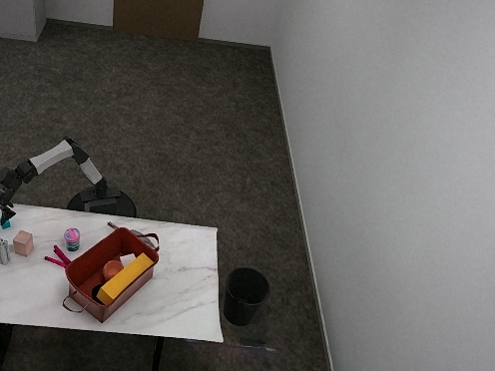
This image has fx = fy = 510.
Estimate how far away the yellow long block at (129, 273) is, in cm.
223.9
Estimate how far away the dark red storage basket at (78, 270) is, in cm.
220.2
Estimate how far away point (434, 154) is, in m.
2.062
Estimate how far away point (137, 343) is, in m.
2.857
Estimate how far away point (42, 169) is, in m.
2.244
